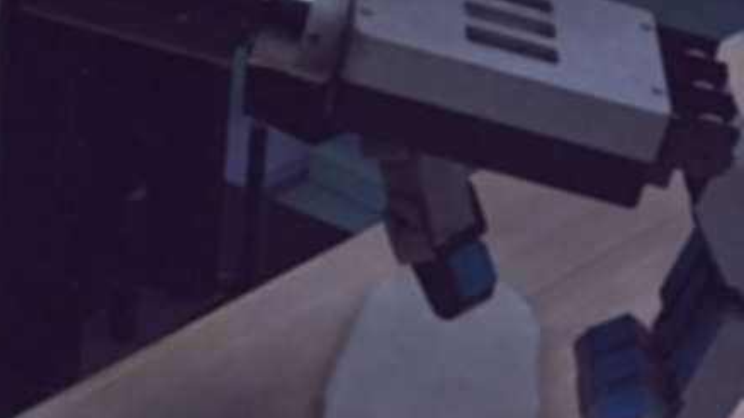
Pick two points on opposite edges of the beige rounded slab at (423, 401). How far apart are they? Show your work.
Physical size ≈ 8.8 cm
Opposite edges: (324, 391), (541, 413)
Size in the image = √((541 − 324)² + (413 − 391)²) = 218 px
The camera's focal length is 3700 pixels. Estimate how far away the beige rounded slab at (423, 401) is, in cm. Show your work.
Depth = focal length × physical size / size in the image = 3700 × 8.8 / 218 = 149.4 cm
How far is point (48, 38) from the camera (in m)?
1.800
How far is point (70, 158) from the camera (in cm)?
182.9
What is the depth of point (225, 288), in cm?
201.9
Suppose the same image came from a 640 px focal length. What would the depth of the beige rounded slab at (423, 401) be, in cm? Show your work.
Depth = focal length × physical size / size in the image = 640 × 8.8 / 218 = 25.8 cm
